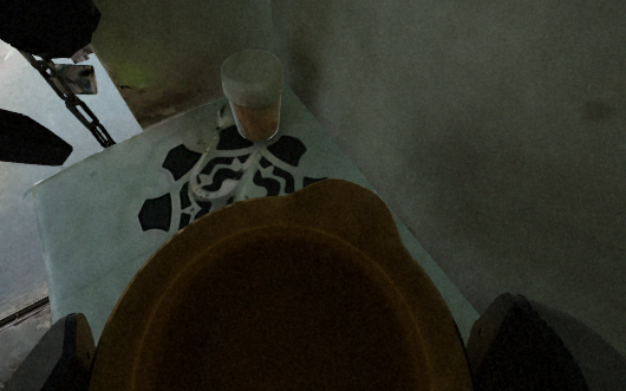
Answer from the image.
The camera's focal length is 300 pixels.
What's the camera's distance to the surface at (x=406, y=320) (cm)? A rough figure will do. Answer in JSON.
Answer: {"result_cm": 15}
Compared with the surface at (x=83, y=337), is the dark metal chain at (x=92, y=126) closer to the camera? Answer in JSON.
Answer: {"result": false}
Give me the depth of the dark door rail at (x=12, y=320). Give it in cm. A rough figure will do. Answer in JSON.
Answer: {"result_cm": 83}
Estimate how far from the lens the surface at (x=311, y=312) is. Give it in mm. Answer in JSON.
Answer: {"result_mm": 201}
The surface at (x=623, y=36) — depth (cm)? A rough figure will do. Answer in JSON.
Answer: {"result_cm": 10}
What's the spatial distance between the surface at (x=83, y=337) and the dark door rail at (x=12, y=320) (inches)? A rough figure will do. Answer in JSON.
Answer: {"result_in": 46}
